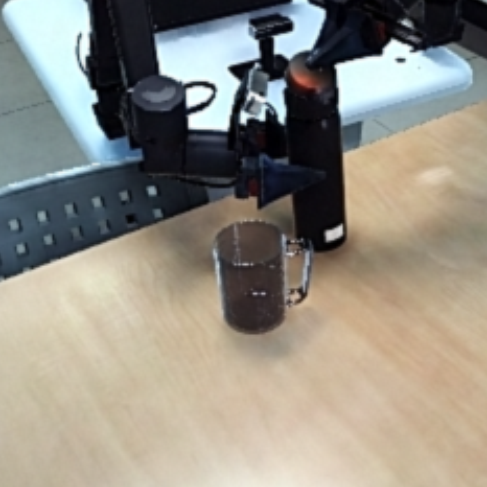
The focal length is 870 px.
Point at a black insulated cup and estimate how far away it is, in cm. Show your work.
Pixel: (304, 109)
Edge pixels: (286, 153), (342, 149)
Size in the image = √((342 - 286)² + (153 - 149)²) = 56 px
True size ≈ 6.4 cm
Distance from the camera = focal length × true size / size in the image = 870 × 6.4 / 56 = 99.4 cm
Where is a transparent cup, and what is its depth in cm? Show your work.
Pixel: (260, 306)
Edge pixels: (263, 222), (263, 331)
Size in the image = 331 - 222 = 109 px
True size ≈ 11.8 cm
Distance from the camera = focal length × true size / size in the image = 870 × 11.8 / 109 = 94.2 cm
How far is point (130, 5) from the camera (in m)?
1.014
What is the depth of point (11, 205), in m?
1.083
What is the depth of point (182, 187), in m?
1.154
